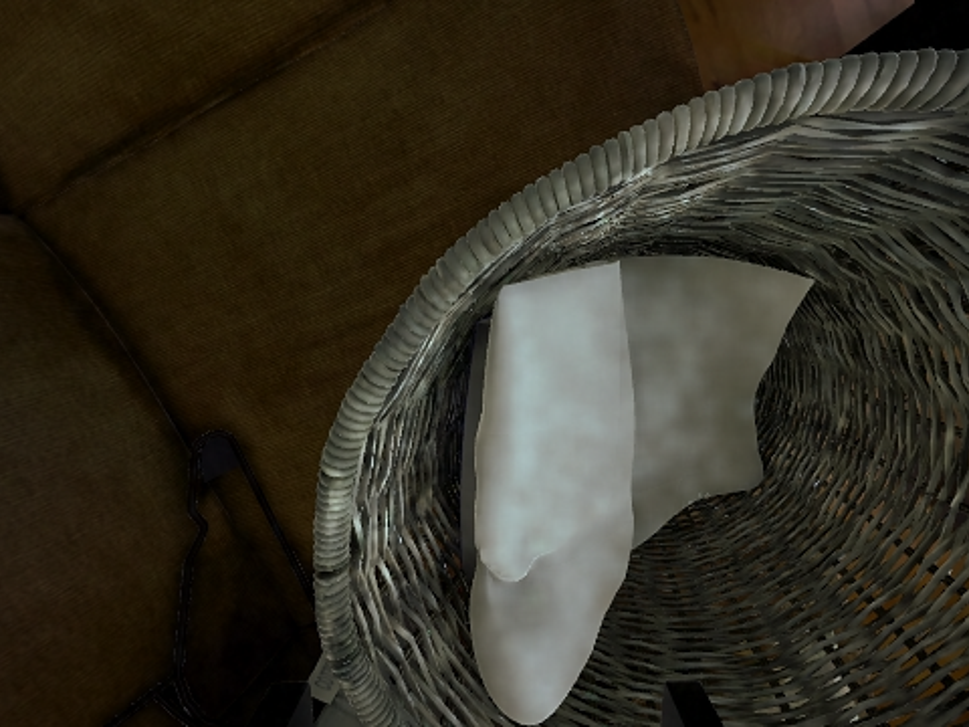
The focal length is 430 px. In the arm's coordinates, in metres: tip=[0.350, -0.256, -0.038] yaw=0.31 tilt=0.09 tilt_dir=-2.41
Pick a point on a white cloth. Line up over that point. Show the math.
White cloth: pixel (685, 364)
Going straight down, the gripper lands at: (504, 528)
Error right in the picture ≈ 0.094 m
Error up in the picture ≈ 0.043 m
Picture right, in the arm's axes = (cos(yaw), sin(yaw)) = (cos(0.31), sin(0.31)) = (0.952, 0.305)
Picture up, in the arm's axes = (-sin(yaw), cos(yaw)) = (-0.305, 0.952)
Move = error right × picture right + error up × picture up = 0.094 × (0.952, 0.305) + 0.043 × (-0.305, 0.952) = (0.076, 0.070) m
Goal = tip + move = (0.350, -0.256) + (0.076, 0.070) = (0.426, -0.186) m
Length of the move = √(0.076² + 0.070²) = 0.103 m
Already lined up (within 0.02 m)? 0.103 ≥ 0.02, so no
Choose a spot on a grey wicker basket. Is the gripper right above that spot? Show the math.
Grey wicker basket: pixel (762, 194)
Going straight down, the gripper lands at: (504, 528)
Error right in the picture ≈ 0.092 m
Error up in the picture ≈ 0.119 m
Picture right, in the arm's axes = (cos(yaw), sin(yaw)) = (cos(0.31), sin(0.31)) = (0.952, 0.305)
Picture up, in the arm's axes = (-sin(yaw), cos(yaw)) = (-0.305, 0.952)
Move = error right × picture right + error up × picture up = 0.092 × (0.952, 0.305) + 0.119 × (-0.305, 0.952) = (0.051, 0.141) m
Goal = tip + move = (0.350, -0.256) + (0.051, 0.141) = (0.401, -0.115) m
Length of the move = √(0.051² + 0.141²) = 0.150 m
Lined up (within 0.02 m)? 0.150 ≥ 0.02, so no
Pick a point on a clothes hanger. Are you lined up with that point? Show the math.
Clothes hanger: pixel (221, 459)
Going straight down, the gripper lands at: (504, 528)
Error right in the picture ≈ -0.298 m
Error up in the picture ≈ -0.086 m (measured in the arm's xy plane; from this camera angle, the point appears above the landing spot)
Picture right, in the arm's axes = (cos(yaw), sin(yaw)) = (cos(0.31), sin(0.31)) = (0.952, 0.305)
Picture up, in the arm's axes = (-sin(yaw), cos(yaw)) = (-0.305, 0.952)
Move = error right × picture right + error up × picture up = -0.298 × (0.952, 0.305) + (-0.086) × (-0.305, 0.952) = (-0.257, -0.173) m
Goal = tip + move = (0.350, -0.256) + (-0.257, -0.173) = (0.093, -0.429) m
Length of the move = √((-0.257)² + (-0.173)²) = 0.310 m
Lined up (within 0.02 m)? 0.310 ≥ 0.02, so no
